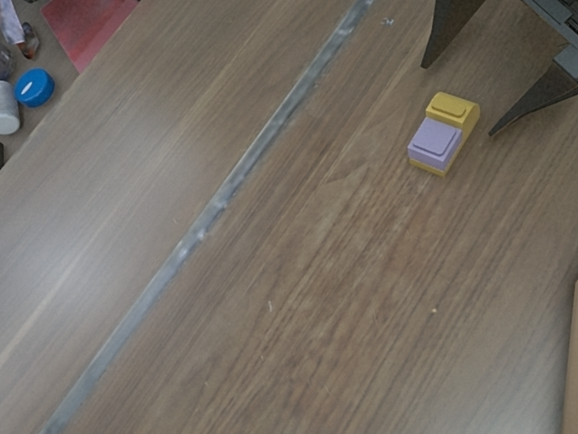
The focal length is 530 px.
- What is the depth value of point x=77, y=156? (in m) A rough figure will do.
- 0.58m.
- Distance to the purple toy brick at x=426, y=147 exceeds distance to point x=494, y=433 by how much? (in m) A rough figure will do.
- 0.06m.
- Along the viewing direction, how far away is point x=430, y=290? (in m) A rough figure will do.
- 0.42m.
